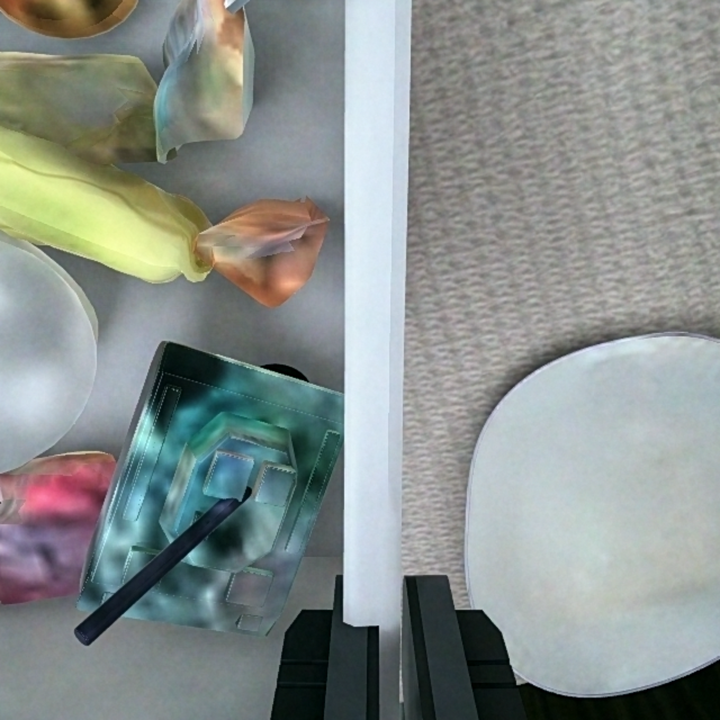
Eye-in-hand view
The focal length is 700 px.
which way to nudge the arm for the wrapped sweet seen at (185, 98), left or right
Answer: left
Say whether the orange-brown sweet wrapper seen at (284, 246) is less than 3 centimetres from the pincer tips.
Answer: no
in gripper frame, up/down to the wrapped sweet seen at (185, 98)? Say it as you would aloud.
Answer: eight centimetres up
